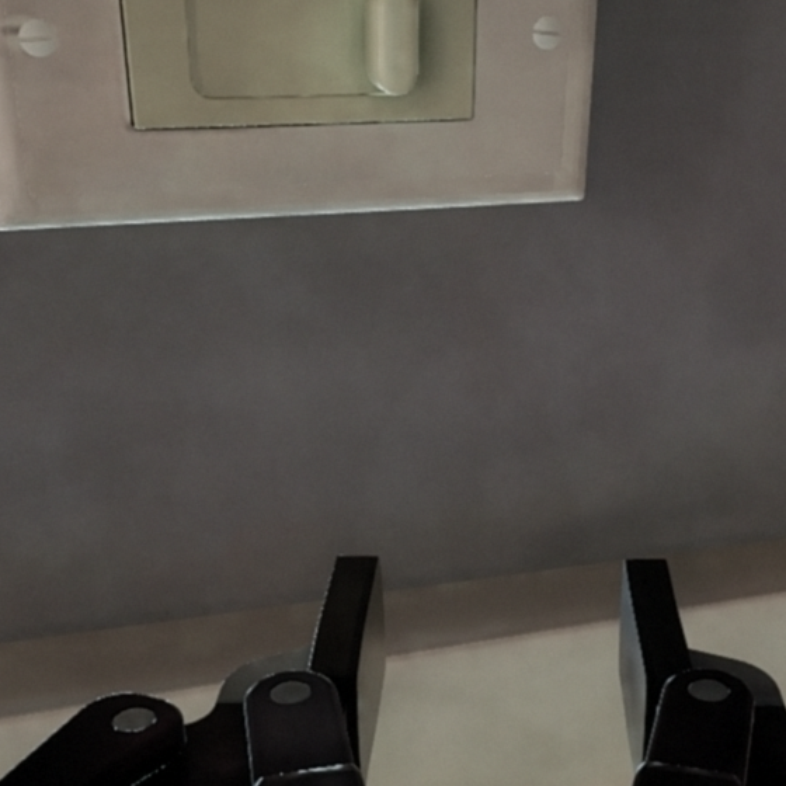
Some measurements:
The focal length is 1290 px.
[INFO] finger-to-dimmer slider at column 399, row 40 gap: 11.0 cm
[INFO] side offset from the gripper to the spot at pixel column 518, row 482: right: 0.4 cm
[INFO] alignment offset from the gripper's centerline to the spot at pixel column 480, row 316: left: 0.5 cm and up: 2.1 cm
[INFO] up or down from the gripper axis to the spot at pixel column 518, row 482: down
